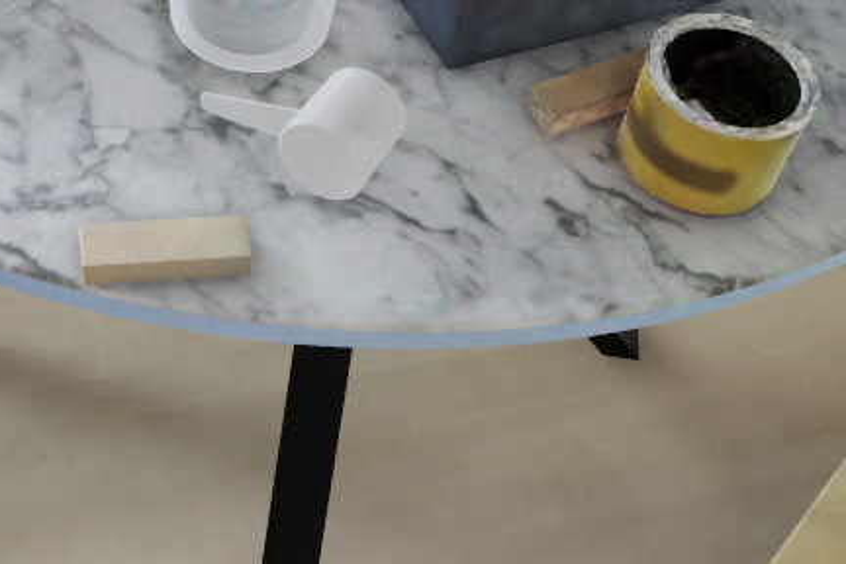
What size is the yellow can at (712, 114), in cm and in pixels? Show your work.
Real size ≈ 10.4 cm
Edges: (666, 207), (758, 23)
Size in pixels = √((758 − 666)² + (207 − 23)²) = 206 px
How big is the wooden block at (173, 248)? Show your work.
Real size ≈ 7.7 cm
Edges: (80, 255), (250, 244)
Size in pixels = √((250 − 80)² + (255 − 244)²) = 170 px
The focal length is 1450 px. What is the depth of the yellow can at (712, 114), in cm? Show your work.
Depth = focal length × real size ÷ size in pixels = 1450 × 10.4 ÷ 206 = 73.2 cm
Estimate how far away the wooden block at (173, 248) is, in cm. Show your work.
Depth = focal length × real size ÷ size in pixels = 1450 × 7.7 ÷ 170 = 65.7 cm
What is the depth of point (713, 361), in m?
1.61
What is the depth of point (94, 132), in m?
0.71
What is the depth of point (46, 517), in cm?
140.5
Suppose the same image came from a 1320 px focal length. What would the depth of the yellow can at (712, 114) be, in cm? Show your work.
Depth = focal length × real size ÷ size in pixels = 1320 × 10.4 ÷ 206 = 66.6 cm
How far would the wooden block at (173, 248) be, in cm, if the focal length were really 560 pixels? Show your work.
Depth = focal length × real size ÷ size in pixels = 560 × 7.7 ÷ 170 = 25.4 cm
